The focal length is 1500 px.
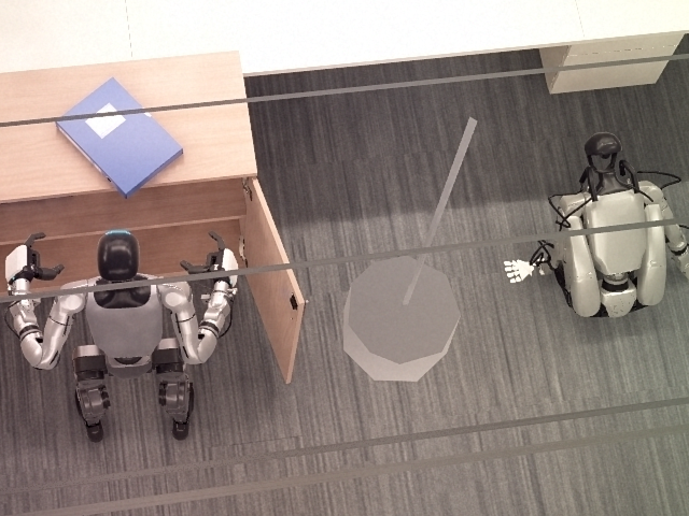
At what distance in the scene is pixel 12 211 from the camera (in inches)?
189.13

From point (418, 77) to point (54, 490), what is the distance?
201.8 cm

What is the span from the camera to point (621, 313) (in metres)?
5.251

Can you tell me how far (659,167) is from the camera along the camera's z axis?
5.591 m

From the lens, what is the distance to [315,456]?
5087 mm

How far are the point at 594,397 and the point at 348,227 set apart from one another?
1.059m

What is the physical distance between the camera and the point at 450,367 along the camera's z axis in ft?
17.196

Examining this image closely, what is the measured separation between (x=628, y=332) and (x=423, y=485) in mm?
934

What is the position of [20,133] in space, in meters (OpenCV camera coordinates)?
(-0.958, -0.368, 4.455)

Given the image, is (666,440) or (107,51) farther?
(666,440)

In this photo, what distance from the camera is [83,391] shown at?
15.458 ft

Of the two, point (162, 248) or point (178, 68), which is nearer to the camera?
point (178, 68)

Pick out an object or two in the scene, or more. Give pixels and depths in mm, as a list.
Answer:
- cabinet door [280,289]: 4616 mm

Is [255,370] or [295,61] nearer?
[295,61]

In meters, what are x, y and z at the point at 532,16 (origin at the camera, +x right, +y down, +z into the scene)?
(0.614, -0.790, 4.907)

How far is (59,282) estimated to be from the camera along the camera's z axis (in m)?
5.155

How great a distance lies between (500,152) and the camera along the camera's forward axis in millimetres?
5559

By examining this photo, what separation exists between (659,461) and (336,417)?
1126 millimetres
